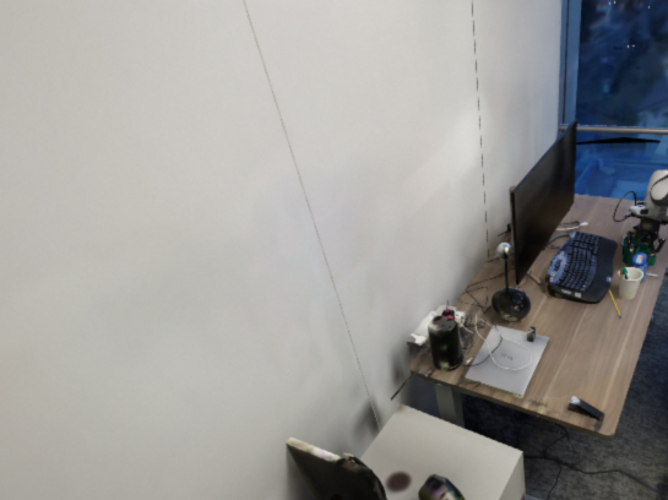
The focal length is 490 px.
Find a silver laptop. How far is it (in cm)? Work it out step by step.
Position in the image: (489, 373)
Edges: (481, 347), (534, 371)
Size in the image = sqrt((534 - 481)^2 + (371 - 347)^2) = 58 px
Physical size ≈ 21.8 cm
Distance from the camera = focal length * physical size / size in the image = 490 * 21.8 / 58 = 184.2 cm
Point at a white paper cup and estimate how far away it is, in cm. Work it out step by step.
Position in the image: (626, 291)
Edges: (630, 267), (630, 298)
Size in the image = 298 - 267 = 31 px
Physical size ≈ 12.6 cm
Distance from the camera = focal length * physical size / size in the image = 490 * 12.6 / 31 = 199.2 cm
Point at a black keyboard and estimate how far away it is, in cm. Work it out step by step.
Position in the image: (591, 264)
Edges: (551, 261), (612, 274)
Size in the image = sqrt((612 - 551)^2 + (274 - 261)^2) = 62 px
Physical size ≈ 25.6 cm
Distance from the camera = focal length * physical size / size in the image = 490 * 25.6 / 62 = 202.3 cm
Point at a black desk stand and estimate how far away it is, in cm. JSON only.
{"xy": [516, 310], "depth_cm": 193.1}
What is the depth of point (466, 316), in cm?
206.7
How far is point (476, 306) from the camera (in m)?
2.105
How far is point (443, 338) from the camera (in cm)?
174.0
